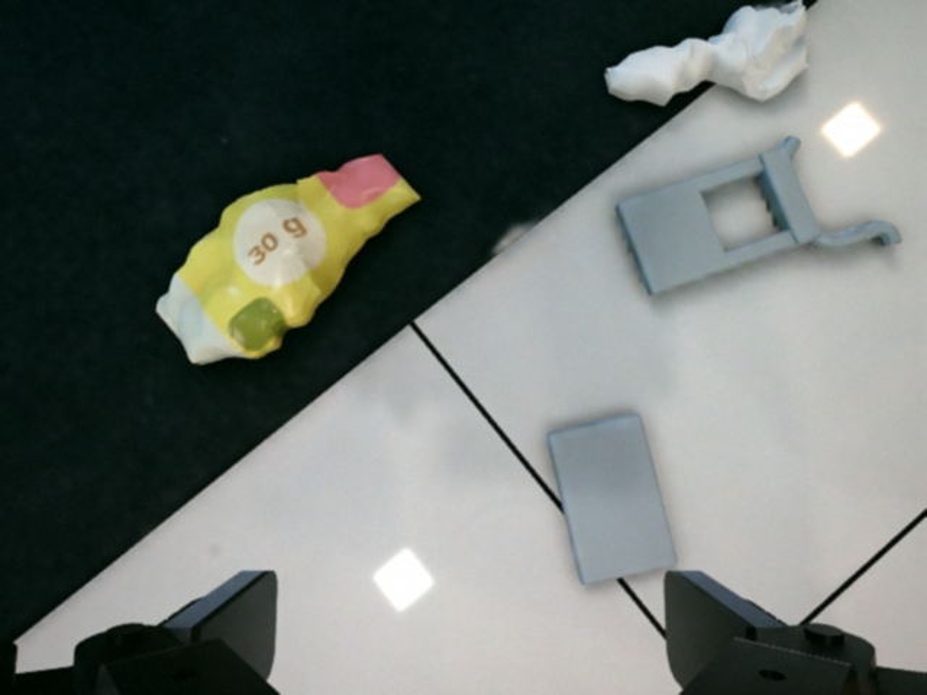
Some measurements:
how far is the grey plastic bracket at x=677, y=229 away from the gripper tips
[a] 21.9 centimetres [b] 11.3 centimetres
[a] 21.9 centimetres

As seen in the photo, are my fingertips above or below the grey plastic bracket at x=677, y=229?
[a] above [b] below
[b] below

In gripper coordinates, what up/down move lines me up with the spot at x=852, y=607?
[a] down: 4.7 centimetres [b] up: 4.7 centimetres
[a] down: 4.7 centimetres

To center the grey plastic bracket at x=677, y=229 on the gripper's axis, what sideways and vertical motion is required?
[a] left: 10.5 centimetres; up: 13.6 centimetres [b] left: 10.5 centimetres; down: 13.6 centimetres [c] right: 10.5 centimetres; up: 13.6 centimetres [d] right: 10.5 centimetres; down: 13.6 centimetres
[c] right: 10.5 centimetres; up: 13.6 centimetres

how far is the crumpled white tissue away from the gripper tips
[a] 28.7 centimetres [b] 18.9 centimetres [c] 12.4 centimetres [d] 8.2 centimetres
[a] 28.7 centimetres

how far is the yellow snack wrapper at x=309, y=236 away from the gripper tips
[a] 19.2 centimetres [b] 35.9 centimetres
[a] 19.2 centimetres

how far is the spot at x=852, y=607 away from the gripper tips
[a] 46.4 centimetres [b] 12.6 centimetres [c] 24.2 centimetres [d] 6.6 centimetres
[c] 24.2 centimetres

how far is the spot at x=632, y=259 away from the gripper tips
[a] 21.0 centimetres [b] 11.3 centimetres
[a] 21.0 centimetres

